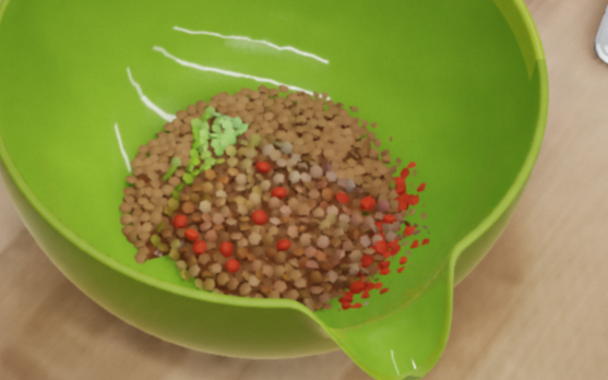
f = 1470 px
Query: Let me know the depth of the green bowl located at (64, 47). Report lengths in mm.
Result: 539 mm
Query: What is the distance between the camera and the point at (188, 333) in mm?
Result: 453 mm
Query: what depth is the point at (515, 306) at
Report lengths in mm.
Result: 542 mm
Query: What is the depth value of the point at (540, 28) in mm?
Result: 620 mm
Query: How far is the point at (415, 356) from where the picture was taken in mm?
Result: 443 mm
